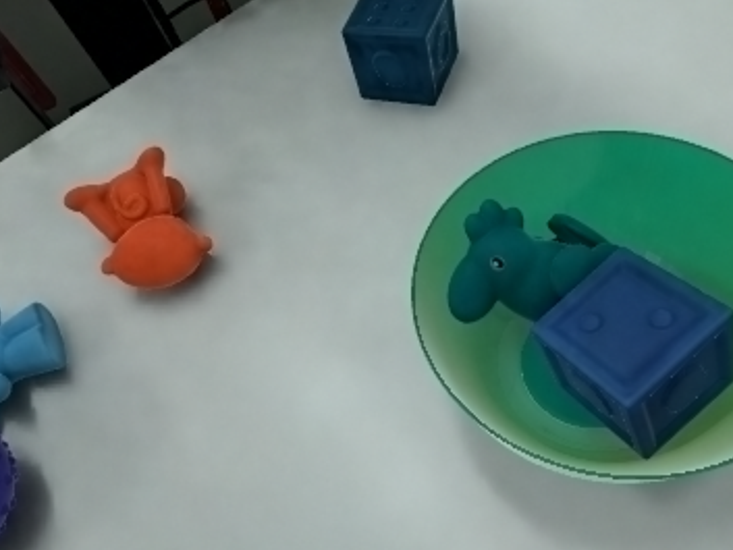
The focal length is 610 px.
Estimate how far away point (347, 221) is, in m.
0.376
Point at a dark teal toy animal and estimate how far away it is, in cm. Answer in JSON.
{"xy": [491, 270], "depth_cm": 26.4}
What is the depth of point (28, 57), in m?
1.685
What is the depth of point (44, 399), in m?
0.354
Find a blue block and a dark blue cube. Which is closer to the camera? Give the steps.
Blue block: pixel (596, 335), depth ≈ 24.2 cm
Dark blue cube: pixel (403, 61), depth ≈ 38.5 cm
Comparison: 24.2 < 38.5
Closer: blue block
